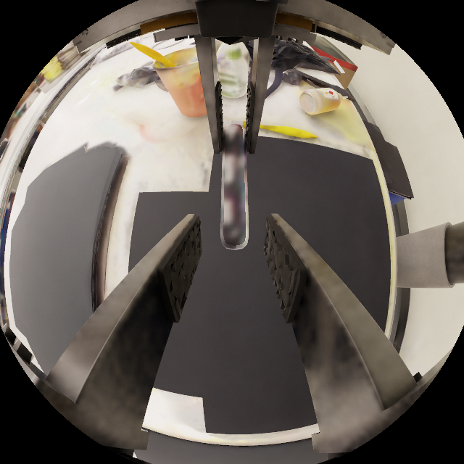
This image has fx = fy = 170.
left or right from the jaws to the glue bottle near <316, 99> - right
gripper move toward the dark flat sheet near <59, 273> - left by 35.4 cm; down by 12.4 cm; forward by 8.2 cm
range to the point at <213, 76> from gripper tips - 9.1 cm
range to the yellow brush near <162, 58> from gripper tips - 35.8 cm
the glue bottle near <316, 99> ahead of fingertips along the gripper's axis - 25.6 cm
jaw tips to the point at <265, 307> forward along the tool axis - 8.9 cm
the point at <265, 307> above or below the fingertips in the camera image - below
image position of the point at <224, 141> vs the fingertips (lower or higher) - higher
